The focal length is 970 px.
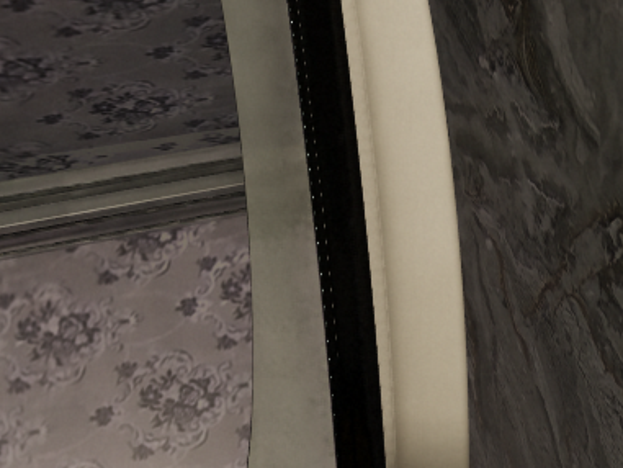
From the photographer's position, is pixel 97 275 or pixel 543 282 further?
pixel 97 275

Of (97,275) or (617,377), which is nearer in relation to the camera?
(617,377)

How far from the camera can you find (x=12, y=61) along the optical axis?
1.693 feet

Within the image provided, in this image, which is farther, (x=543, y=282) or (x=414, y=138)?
(x=543, y=282)

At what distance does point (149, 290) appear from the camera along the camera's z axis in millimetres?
642

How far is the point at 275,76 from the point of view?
22.3cm

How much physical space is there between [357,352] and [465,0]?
267 millimetres

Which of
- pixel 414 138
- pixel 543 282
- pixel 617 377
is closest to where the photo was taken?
pixel 414 138

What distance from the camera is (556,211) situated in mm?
279

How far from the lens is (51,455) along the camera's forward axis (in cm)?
59.9

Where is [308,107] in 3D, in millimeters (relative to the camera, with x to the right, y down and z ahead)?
(0, -8, 65)

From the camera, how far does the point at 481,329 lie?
0.355 metres

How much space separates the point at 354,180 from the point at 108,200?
550mm

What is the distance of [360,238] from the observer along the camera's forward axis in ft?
0.218

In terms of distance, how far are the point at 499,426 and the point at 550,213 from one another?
0.105 metres

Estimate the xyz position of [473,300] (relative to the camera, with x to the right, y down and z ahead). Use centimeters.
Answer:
(6.0, 2.5, 35.8)

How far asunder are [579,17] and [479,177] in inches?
3.62

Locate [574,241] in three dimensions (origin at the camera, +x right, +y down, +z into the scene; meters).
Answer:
(0.075, 0.002, 0.271)

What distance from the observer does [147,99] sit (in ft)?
1.916

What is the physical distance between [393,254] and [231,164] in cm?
53.4

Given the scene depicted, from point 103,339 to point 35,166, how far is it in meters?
0.118

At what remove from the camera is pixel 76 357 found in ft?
2.037

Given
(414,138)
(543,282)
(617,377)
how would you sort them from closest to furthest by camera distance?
(414,138) < (617,377) < (543,282)
